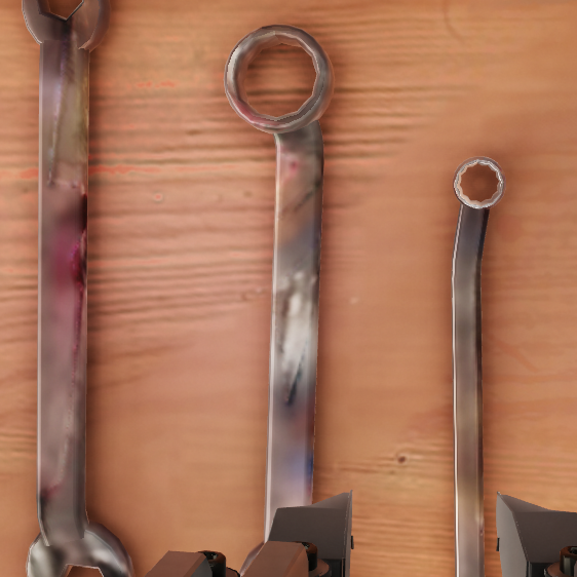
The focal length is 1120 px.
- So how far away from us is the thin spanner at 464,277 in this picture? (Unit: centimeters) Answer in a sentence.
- Looking through the camera, the thin spanner at 464,277 is about 29.5 centimeters away.
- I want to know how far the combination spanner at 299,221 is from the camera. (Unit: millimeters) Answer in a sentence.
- The camera is separated from the combination spanner at 299,221 by 302 millimeters.
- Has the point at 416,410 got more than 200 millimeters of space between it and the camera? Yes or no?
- Yes
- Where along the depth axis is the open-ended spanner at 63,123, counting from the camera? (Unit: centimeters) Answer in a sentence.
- The open-ended spanner at 63,123 sits 31.2 centimeters from the camera.
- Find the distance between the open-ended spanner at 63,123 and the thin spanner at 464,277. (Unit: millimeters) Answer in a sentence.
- Taking depth into account, the open-ended spanner at 63,123 and the thin spanner at 464,277 are 117 millimeters apart.
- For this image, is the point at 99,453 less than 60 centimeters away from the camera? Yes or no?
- Yes
